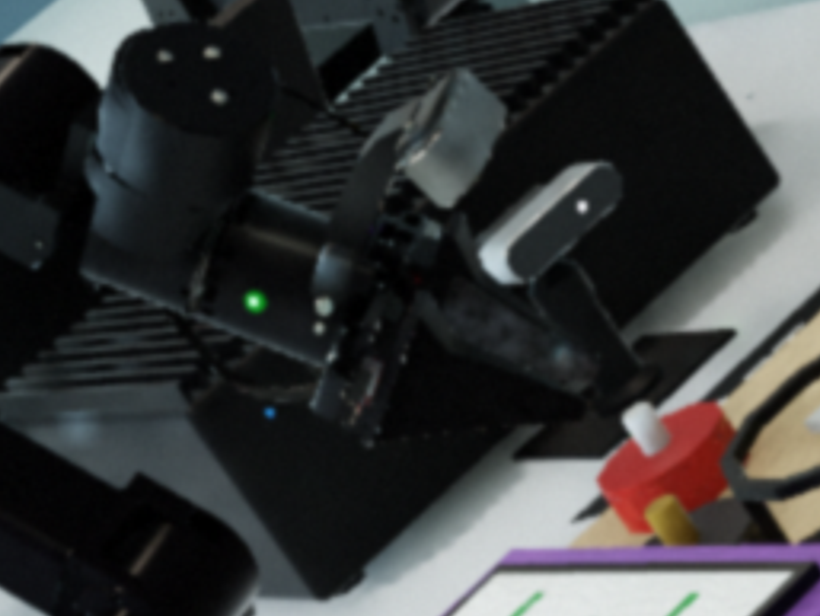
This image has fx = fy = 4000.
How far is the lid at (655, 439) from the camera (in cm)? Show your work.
Physical size ≈ 5.6 cm
Edge pixels: (596, 479), (711, 402)
Size in the image = sqrt((711 - 596)^2 + (479 - 402)^2) = 138 px
Depth = focal length * physical size / size in the image = 4000 * 5.6 / 138 = 162.3 cm
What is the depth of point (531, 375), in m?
1.577
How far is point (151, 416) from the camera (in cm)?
196.5
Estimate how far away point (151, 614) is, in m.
1.712
